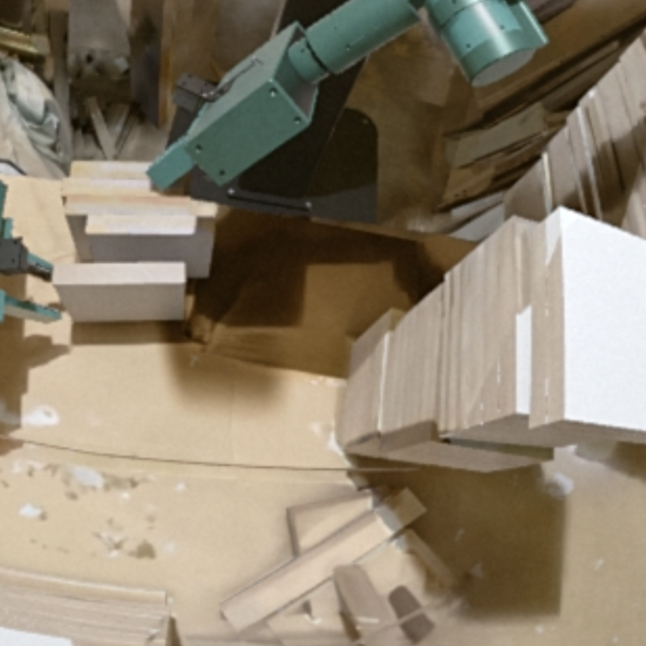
estimated depth of the spot at (x=34, y=111):
41.1 inches.
the rectangular block @ (x=149, y=297) camera distance:
19.9 inches.
the stacked slab @ (x=517, y=366) depth estimate:
11.1 inches.
